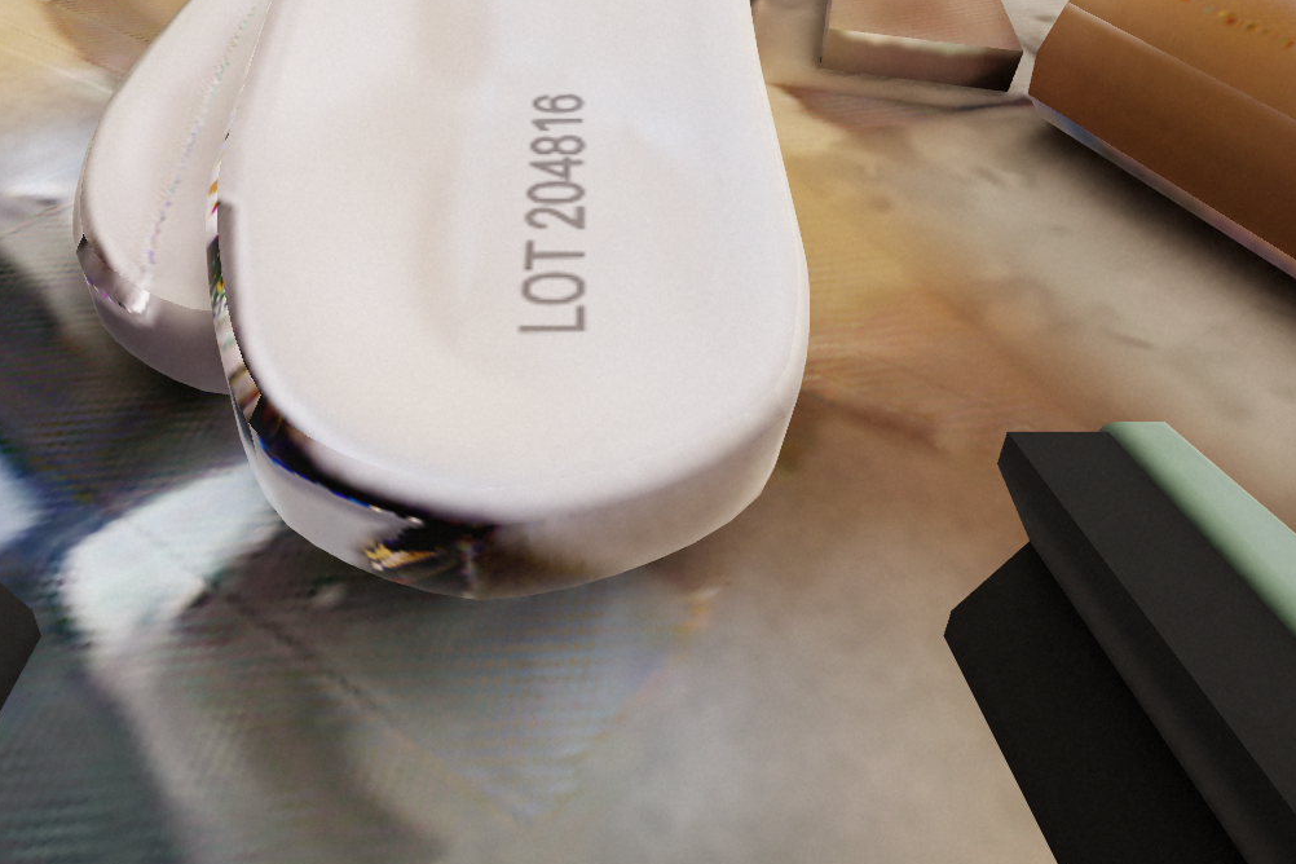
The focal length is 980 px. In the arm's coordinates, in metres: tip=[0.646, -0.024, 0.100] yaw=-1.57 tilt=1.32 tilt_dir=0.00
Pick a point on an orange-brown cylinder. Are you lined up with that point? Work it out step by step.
Orange-brown cylinder: at (1173, 38)
Spot straight below the gripper: (495, 490)
Offset right in the picture ≈ 0.125 m
Offset up in the picture ≈ 0.112 m
Picture right, in the arm's axes = (cos(yaw), sin(yaw)) = (cos(-1.57), sin(-1.57)) = (0.001, -1.000)
Picture up, in the arm's axes = (-sin(yaw), cos(yaw)) = (1.000, 0.001)
Move = offset right × picture right + offset up × picture up = 0.125 × (0.001, -1.000) + 0.112 × (1.000, 0.001) = (0.112, -0.125) m
Target = tip + move = (0.646, -0.024) + (0.112, -0.125) = (0.758, -0.149) m
Length of the move = √(0.112² + (-0.125)²) = 0.168 m
Lined up (within 0.02 m)? 0.168 ≥ 0.02, so no
